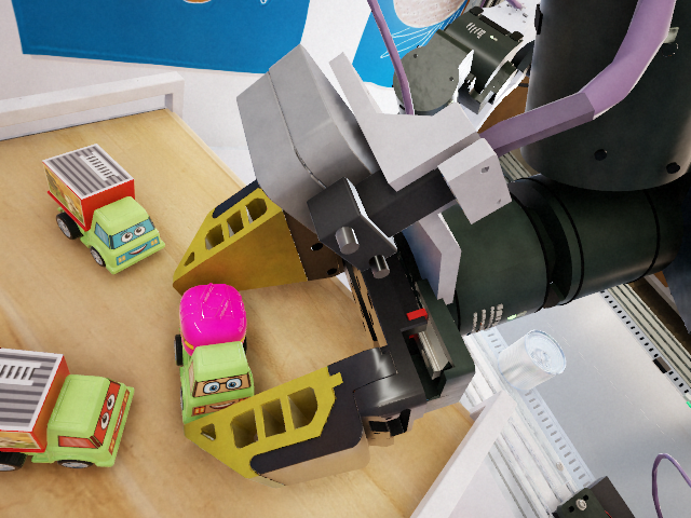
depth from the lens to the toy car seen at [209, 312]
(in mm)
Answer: 168 millimeters
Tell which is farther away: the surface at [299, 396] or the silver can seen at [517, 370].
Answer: the silver can seen at [517, 370]
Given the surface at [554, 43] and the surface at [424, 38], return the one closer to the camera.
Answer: the surface at [554, 43]
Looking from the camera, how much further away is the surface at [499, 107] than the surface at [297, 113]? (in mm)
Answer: 1273 millimeters
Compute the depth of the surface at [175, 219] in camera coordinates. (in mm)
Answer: 235 millimeters
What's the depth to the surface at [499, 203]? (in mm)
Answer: 94 millimeters
